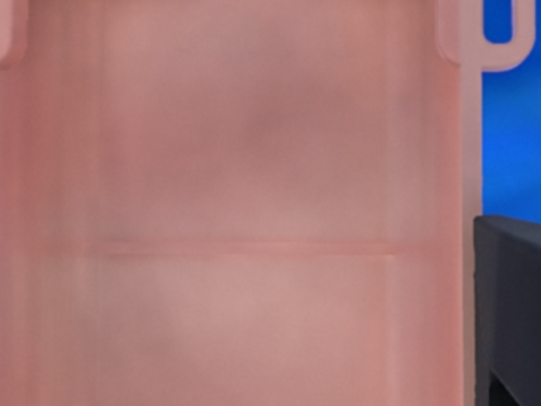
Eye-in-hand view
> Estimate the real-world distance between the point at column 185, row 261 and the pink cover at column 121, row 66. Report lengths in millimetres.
19 mm.
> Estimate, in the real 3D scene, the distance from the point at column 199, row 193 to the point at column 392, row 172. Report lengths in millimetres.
18 mm.
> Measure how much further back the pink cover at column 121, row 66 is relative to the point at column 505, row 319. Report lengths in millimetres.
29 mm.
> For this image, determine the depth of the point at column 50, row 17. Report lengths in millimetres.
82 mm.
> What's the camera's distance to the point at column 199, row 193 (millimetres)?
82 mm.
